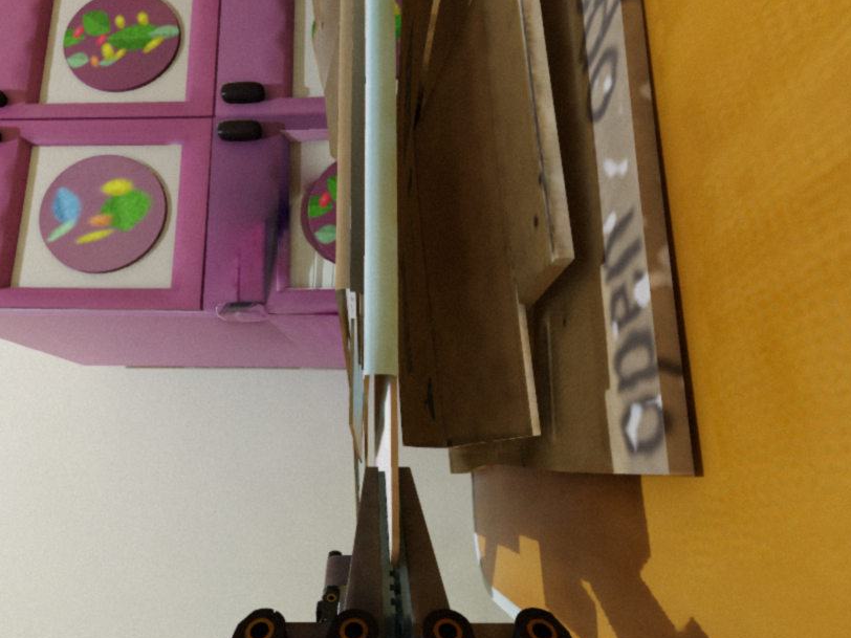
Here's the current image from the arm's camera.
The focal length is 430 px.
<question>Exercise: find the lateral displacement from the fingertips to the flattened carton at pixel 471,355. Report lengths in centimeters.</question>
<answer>Right 4.0 centimeters</answer>
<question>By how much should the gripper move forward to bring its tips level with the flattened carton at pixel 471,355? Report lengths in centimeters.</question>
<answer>5.9 centimeters</answer>
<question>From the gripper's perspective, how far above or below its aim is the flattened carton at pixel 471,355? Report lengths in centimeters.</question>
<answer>Up 3.4 centimeters</answer>
